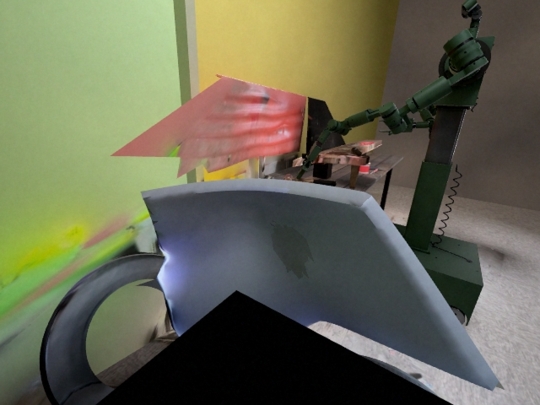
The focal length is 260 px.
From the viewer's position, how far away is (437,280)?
1.399m

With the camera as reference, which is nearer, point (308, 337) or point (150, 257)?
point (308, 337)

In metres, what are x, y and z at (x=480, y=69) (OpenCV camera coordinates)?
(0.937, -0.592, 1.139)

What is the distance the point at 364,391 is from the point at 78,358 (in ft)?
2.798

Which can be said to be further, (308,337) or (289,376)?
(308,337)

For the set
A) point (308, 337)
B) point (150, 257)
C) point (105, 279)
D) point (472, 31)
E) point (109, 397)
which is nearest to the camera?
point (109, 397)

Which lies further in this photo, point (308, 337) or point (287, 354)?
point (308, 337)

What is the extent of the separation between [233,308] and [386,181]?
246.7 cm

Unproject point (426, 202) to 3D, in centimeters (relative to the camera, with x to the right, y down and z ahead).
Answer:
(91.9, 0.2, 150.3)

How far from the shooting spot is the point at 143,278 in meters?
1.022

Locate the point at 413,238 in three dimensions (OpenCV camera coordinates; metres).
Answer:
(0.897, 0.224, 1.595)

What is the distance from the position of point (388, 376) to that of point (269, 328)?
28.2 centimetres

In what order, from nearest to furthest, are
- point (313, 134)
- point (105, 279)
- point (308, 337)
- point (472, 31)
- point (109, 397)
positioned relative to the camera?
point (109, 397)
point (308, 337)
point (105, 279)
point (472, 31)
point (313, 134)

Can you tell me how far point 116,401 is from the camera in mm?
484

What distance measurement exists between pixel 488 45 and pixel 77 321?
6.406 ft

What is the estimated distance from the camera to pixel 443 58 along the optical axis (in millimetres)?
1200

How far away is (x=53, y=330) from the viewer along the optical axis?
80.2cm

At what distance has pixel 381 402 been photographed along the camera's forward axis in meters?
0.501

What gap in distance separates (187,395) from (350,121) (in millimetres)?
1237

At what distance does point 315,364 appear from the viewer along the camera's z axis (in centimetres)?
56.8

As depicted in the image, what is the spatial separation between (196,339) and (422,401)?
496 millimetres

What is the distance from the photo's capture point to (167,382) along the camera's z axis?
52.0cm

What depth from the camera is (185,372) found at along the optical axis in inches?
21.28
